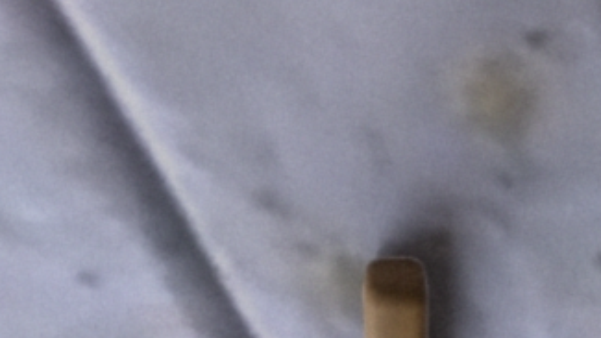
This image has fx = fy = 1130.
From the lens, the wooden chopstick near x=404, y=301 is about 12.0 centimeters away.
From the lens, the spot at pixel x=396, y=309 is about 12.1 centimeters away.
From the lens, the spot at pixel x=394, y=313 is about 12.1 centimeters away.
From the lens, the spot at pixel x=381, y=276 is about 12.2 centimeters away.
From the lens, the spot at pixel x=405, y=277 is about 12.1 centimeters away.
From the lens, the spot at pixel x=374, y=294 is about 12.1 centimeters away.
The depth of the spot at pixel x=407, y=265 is 12.3 centimeters.
